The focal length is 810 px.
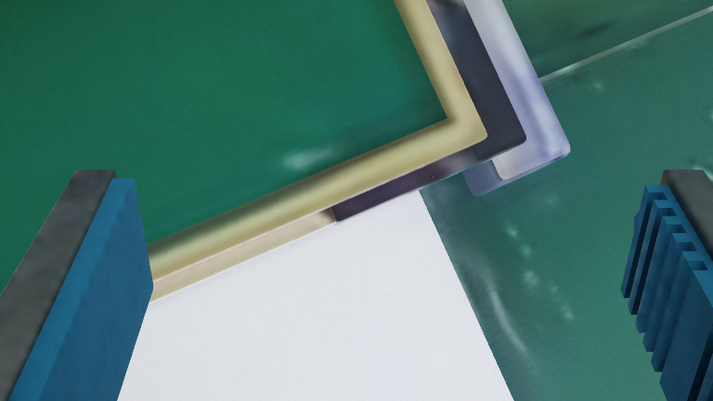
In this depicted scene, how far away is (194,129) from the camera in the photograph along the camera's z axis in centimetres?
31.7

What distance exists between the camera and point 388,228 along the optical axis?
409mm

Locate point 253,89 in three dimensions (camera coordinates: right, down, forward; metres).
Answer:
(-0.041, -0.044, 0.322)

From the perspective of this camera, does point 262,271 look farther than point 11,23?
Yes

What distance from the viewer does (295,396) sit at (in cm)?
39.2

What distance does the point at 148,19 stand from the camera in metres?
0.321

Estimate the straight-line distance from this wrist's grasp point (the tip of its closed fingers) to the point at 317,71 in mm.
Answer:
211

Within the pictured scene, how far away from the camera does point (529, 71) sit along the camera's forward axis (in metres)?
0.377

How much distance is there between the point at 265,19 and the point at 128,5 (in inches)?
2.14

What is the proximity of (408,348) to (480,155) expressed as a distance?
11.3 cm

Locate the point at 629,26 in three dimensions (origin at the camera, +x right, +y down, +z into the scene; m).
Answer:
(0.155, -0.099, 0.459)

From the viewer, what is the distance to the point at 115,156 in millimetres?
311

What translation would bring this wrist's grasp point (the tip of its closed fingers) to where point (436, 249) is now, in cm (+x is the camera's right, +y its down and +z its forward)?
(3.6, 2.0, 28.6)

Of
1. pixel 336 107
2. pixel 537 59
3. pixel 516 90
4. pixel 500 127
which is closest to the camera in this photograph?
pixel 336 107

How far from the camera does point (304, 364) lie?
39.4 centimetres

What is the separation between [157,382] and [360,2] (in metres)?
0.201

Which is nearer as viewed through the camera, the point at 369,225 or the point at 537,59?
the point at 369,225

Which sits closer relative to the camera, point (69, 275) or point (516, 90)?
point (69, 275)

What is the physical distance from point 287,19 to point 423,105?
0.215 ft

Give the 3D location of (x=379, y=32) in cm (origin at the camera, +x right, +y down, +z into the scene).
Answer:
(0.9, -6.9, 33.2)

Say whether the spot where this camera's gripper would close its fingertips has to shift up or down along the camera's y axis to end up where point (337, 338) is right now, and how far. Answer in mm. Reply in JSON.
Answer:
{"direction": "down", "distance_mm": 63}

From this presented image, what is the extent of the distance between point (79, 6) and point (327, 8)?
0.321 ft

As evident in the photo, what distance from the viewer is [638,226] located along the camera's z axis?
4.78 inches

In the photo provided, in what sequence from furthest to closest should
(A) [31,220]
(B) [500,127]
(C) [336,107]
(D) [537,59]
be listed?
(D) [537,59] → (B) [500,127] → (C) [336,107] → (A) [31,220]

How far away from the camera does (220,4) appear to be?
0.325m

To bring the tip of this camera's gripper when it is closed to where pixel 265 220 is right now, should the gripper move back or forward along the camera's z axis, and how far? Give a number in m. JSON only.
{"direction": "forward", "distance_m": 0.191}

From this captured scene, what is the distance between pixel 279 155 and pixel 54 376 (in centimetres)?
23.5
